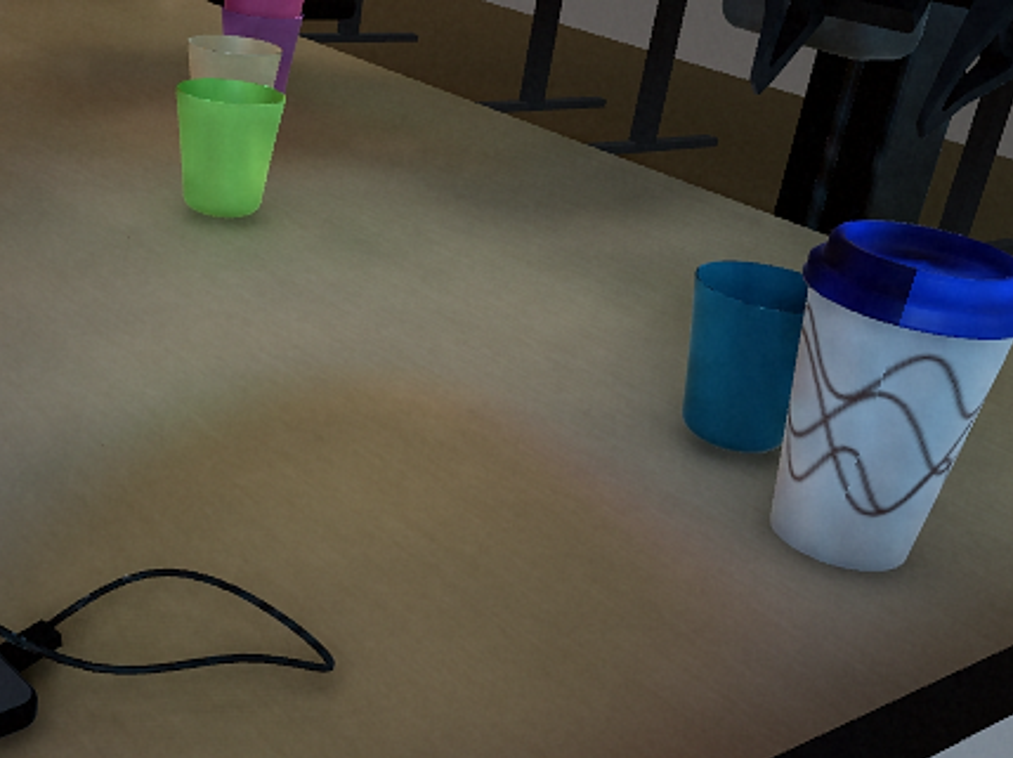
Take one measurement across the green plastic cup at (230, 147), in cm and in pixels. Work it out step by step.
Actual size ≈ 6.6 cm
Opposite edges: (180, 147), (273, 147)
Apparent size = 273 - 180 = 93 px
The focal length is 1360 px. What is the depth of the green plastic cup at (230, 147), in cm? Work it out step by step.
Distance = focal length × actual size / apparent size = 1360 × 6.6 / 93 = 96.5 cm
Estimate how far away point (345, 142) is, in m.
1.213
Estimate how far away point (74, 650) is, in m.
0.495
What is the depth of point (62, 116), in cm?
117.8
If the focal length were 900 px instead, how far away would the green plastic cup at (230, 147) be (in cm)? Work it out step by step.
Distance = focal length × actual size / apparent size = 900 × 6.6 / 93 = 63.9 cm
